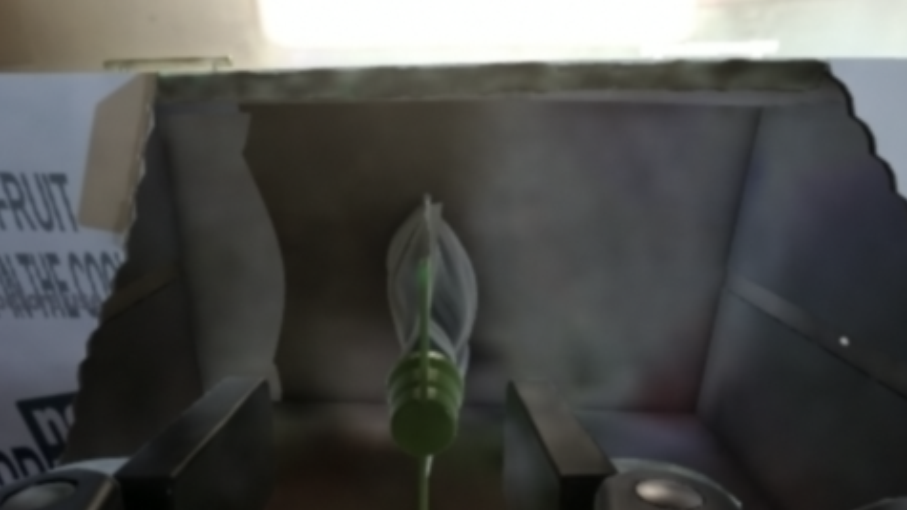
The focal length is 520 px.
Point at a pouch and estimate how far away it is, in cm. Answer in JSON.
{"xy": [417, 400], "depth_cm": 9.9}
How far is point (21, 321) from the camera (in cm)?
9.5
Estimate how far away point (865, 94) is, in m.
0.077
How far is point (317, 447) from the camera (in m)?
0.220
